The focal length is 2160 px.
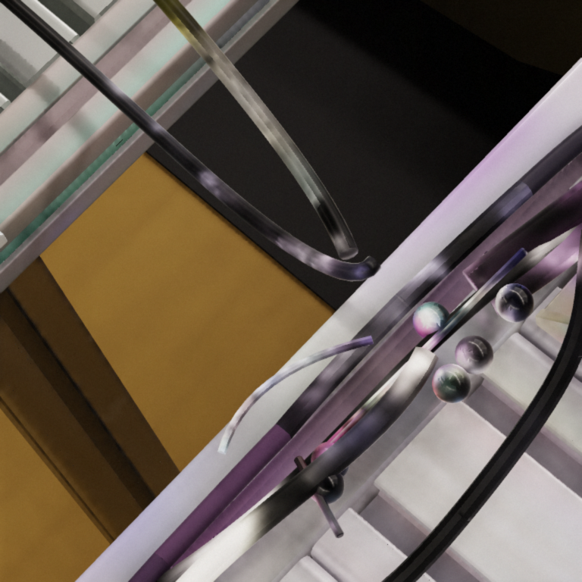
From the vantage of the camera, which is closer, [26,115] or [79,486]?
[26,115]

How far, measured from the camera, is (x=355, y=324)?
56.5cm

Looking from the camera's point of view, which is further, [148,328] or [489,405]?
[148,328]

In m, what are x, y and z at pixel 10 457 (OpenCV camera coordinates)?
(-0.180, 0.107, 1.383)

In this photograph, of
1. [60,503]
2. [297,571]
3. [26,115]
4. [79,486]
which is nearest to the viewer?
[297,571]

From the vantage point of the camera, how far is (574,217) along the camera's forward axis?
0.550 m

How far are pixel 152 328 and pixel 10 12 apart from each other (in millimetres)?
735

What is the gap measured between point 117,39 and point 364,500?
0.188 m

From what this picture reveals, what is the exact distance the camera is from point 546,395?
488 mm

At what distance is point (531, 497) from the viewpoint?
1.764 feet

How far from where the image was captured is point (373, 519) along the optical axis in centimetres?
55.2

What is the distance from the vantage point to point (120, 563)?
549mm

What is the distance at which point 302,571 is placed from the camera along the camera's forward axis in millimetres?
540

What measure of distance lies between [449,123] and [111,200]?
0.231 meters

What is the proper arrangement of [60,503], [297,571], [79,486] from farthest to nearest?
[60,503]
[79,486]
[297,571]

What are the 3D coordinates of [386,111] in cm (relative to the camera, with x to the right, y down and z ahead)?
(6.4, -11.9, 143.4)

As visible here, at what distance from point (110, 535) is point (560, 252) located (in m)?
0.497

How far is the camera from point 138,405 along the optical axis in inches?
54.44

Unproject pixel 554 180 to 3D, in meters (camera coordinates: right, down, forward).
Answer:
(0.072, -0.030, 0.586)

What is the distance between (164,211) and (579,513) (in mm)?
924

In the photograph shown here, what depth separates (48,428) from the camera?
841 millimetres

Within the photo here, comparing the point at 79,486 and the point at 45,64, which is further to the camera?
the point at 79,486

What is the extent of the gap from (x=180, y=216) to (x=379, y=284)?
872 mm
